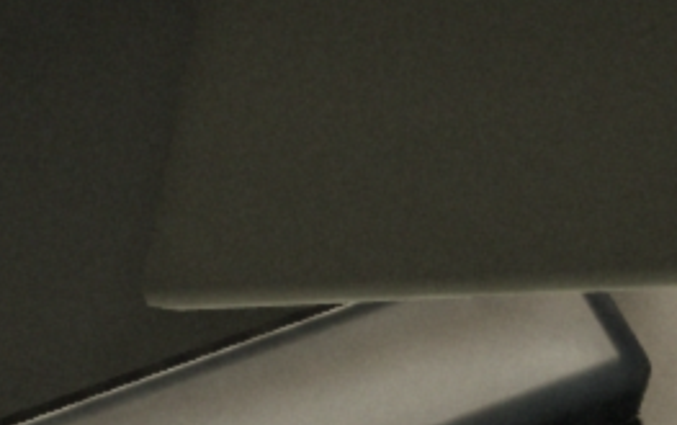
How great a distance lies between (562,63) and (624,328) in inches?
6.66

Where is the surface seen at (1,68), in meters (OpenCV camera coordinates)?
(-0.029, -0.012, 0.229)

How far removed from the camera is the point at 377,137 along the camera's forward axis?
0.262 metres

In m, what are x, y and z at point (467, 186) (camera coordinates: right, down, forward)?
(0.013, -0.003, 0.274)

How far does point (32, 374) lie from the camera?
32.4 centimetres

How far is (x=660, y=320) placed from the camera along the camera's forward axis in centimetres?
42.6

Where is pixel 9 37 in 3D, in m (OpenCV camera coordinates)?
(-0.028, -0.015, 0.223)

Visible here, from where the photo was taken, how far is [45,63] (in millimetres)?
232

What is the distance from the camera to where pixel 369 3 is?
233 mm

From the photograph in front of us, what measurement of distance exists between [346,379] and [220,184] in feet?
0.415

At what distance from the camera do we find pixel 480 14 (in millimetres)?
234

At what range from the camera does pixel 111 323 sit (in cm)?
31.7

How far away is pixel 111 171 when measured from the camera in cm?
26.6

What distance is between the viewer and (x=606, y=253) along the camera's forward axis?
0.957ft
